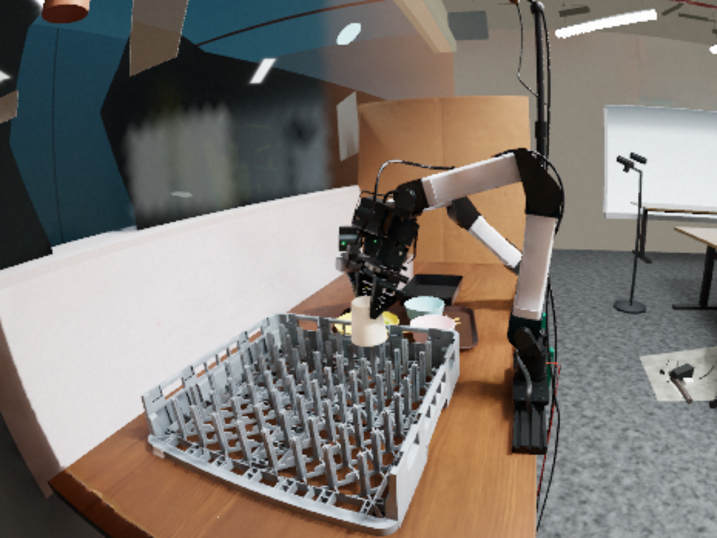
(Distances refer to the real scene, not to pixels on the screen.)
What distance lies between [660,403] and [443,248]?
1.467 meters

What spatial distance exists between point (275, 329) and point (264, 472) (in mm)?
497

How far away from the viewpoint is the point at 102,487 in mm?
519

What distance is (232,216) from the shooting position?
104.9 cm

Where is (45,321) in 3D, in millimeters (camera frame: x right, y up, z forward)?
(-557, -94, 550)

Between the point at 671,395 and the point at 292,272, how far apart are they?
2.065m

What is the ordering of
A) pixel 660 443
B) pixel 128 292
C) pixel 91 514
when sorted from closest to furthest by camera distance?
pixel 91 514
pixel 128 292
pixel 660 443

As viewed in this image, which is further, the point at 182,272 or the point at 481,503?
the point at 182,272

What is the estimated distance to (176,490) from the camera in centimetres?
53.7

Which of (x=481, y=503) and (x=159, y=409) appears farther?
(x=159, y=409)

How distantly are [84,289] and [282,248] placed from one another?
2.391 ft

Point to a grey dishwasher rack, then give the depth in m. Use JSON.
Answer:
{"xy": [444, 346], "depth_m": 0.866}

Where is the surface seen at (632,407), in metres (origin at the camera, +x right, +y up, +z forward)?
(1.400, -0.743, 1.624)

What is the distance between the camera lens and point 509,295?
1329 mm

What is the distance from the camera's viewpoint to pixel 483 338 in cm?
102.1

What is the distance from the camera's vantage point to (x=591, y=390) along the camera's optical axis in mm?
1857

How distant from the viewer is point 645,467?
1.216 meters

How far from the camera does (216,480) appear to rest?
1.834 ft

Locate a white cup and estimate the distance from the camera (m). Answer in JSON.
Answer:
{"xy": [367, 333], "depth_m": 0.775}
